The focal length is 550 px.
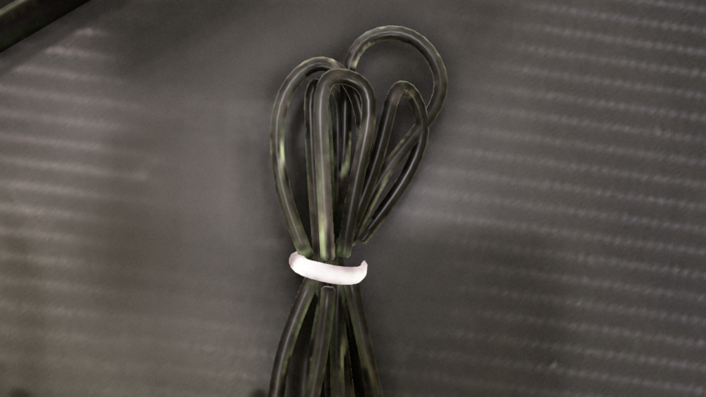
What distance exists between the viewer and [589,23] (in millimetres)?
142

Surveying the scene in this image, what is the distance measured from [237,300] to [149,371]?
0.088ft

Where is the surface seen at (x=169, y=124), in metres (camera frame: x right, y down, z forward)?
(-0.046, -0.018, 0.136)

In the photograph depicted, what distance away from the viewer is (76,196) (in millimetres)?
134

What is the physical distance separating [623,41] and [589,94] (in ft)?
0.056

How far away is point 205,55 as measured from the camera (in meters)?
0.138

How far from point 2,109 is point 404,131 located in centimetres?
9.9

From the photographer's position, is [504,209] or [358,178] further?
[504,209]

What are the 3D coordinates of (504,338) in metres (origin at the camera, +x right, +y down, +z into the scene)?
(0.037, 0.035, 0.136)

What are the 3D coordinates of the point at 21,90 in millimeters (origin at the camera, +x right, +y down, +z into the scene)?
(-82, -27, 136)

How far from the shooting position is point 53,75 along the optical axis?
0.446 feet

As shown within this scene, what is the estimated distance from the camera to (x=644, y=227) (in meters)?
0.139

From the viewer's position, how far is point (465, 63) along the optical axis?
0.140 meters

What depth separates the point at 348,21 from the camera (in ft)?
0.458

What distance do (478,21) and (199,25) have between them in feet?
0.233

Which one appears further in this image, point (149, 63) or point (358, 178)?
point (149, 63)

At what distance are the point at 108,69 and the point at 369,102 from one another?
6.9 cm

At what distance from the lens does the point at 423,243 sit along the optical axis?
137mm

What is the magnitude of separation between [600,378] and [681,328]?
0.080ft

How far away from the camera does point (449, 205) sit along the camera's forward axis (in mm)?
138

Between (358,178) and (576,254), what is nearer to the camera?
(358,178)
